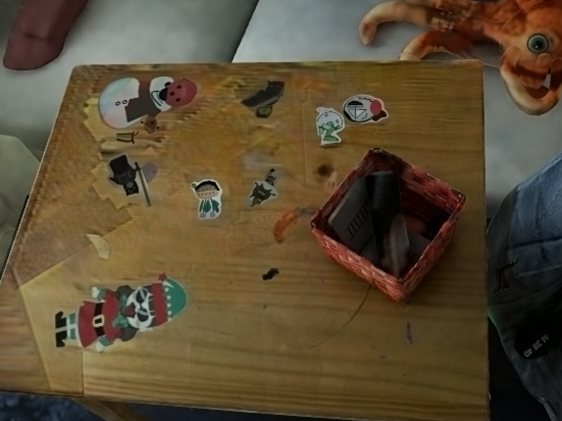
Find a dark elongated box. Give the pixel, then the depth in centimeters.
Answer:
(386, 190), 76.0 centimeters

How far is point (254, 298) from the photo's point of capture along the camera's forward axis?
793mm

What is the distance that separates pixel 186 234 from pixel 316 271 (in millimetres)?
179

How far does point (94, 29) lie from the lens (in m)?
1.858

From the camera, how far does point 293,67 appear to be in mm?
963

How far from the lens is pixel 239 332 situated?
0.774 meters

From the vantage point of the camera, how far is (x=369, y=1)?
173.7 centimetres

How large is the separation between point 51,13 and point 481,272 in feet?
4.800

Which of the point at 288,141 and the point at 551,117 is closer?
the point at 288,141

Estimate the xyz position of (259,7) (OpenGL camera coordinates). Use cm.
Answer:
(-5.7, 54.7, -182.2)

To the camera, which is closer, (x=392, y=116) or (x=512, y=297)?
(x=512, y=297)

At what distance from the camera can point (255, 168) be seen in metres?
0.886

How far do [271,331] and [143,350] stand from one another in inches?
6.09

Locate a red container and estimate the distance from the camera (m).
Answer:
(437,205), 0.772 m

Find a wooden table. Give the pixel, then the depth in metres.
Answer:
(216, 224), 0.853 metres

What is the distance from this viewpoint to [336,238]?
31.55 inches

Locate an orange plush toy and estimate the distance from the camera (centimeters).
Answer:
(533, 4), 139.1 centimeters

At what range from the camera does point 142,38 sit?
181.2cm

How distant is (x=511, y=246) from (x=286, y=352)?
0.293 m

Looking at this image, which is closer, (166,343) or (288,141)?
(166,343)

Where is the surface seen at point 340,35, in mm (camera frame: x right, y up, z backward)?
(150, 443, -1691)
